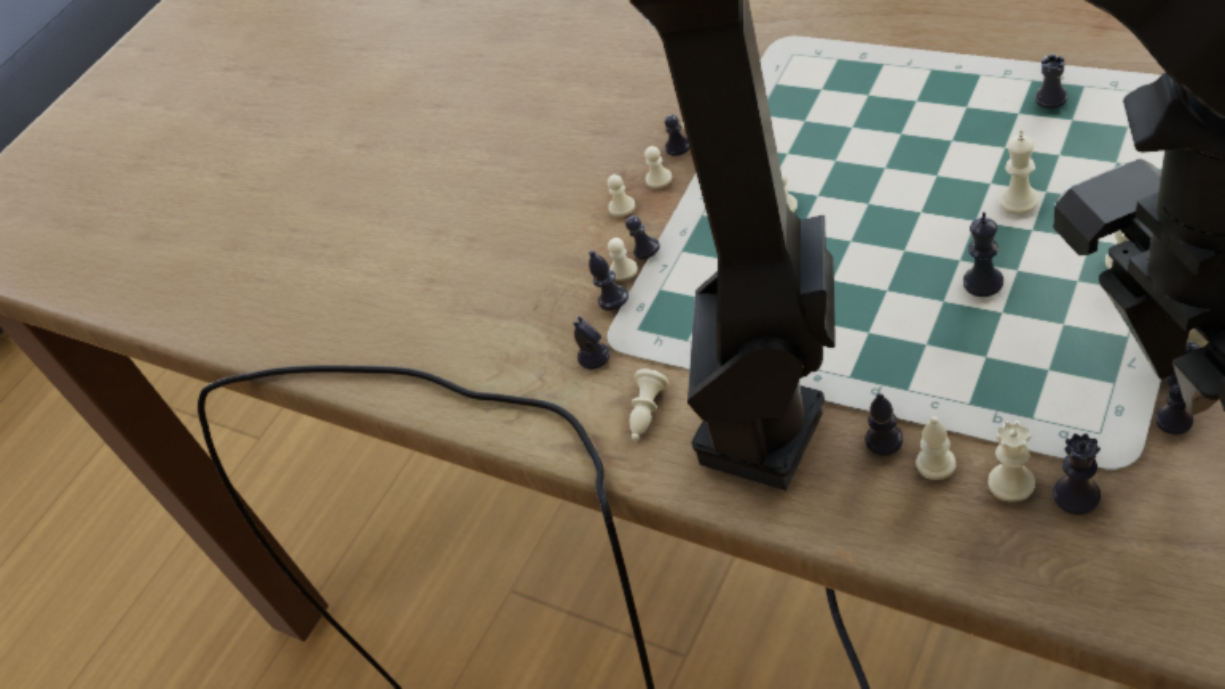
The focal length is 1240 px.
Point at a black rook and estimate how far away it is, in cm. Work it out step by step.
Pixel: (1055, 66)
Endpoints: (1051, 54), (1051, 108)
Size in pixels = 108 - 54 = 54 px
Actual size: about 3.9 cm
Depth = focal length * actual size / size in pixels = 1240 * 3.9 / 54 = 89.6 cm
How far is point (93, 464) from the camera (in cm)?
195.4
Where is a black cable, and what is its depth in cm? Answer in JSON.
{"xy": [307, 369], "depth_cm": 90.7}
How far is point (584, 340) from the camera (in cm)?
83.7
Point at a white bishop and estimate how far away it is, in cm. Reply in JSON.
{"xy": [938, 460], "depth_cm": 73.0}
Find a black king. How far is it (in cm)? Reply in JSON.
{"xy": [981, 228], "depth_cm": 77.7}
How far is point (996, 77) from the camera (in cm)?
95.0
